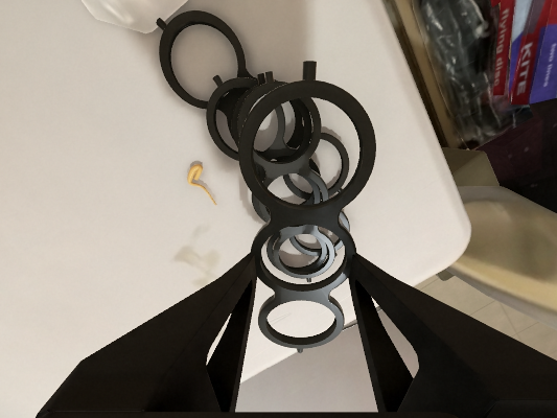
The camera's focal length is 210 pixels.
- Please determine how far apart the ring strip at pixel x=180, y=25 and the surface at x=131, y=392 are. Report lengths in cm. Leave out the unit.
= 18.1
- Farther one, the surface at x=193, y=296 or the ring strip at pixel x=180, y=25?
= ring strip at pixel x=180, y=25
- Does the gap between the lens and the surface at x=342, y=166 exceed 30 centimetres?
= no
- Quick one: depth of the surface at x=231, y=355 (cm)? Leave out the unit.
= 8.5
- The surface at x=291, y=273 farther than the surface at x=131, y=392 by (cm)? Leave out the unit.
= 15.3
